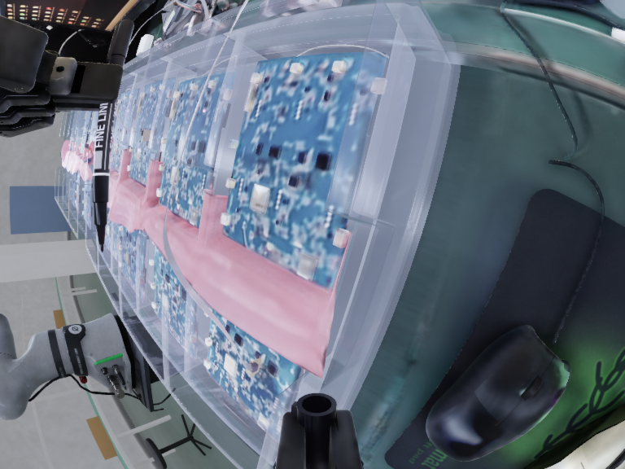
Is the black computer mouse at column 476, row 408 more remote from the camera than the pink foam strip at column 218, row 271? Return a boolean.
false
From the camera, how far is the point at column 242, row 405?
The point at column 242, row 405 sits about 223 millimetres away.
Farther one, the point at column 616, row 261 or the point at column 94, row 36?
I think the point at column 94, row 36.
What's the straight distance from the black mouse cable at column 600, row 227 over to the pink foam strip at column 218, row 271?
Around 263 millimetres, point to point.
